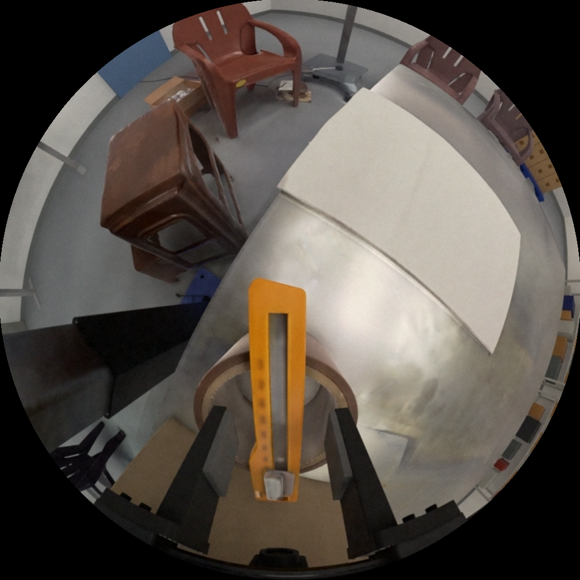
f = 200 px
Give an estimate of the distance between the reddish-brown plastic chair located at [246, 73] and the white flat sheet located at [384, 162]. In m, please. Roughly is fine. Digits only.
1.08
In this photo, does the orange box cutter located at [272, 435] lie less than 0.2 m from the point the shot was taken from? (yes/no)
yes
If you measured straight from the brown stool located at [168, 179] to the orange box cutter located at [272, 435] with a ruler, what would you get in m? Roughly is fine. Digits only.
0.50
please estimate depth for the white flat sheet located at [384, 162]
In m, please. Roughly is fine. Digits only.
0.17
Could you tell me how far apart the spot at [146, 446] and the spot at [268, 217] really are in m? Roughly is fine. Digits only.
0.25
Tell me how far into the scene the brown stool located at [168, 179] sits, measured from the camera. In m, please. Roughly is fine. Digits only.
0.35
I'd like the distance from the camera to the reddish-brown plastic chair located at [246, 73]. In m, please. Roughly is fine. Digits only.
0.57
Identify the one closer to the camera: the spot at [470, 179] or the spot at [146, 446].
spot at [146, 446]
